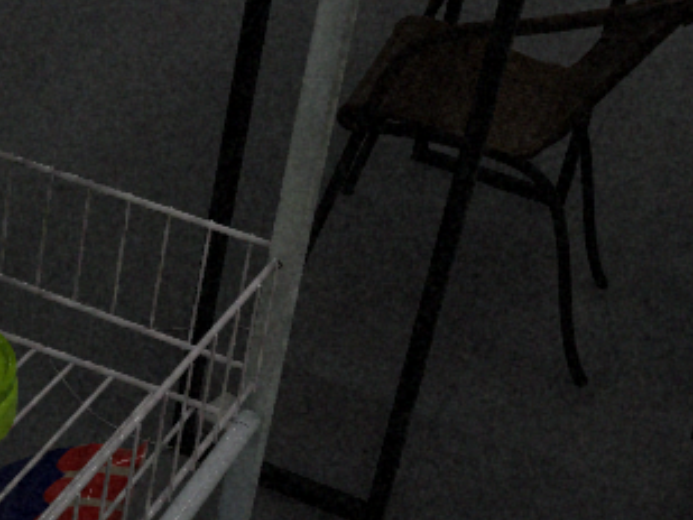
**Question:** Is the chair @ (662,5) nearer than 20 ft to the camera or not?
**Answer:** Yes

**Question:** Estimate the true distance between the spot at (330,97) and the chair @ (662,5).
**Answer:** Around 5.3 ft

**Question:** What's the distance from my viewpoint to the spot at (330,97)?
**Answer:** Around 2.4 ft

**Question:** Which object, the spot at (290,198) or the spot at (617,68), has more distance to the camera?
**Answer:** The spot at (617,68)

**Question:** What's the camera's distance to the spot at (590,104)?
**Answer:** Around 7.8 ft

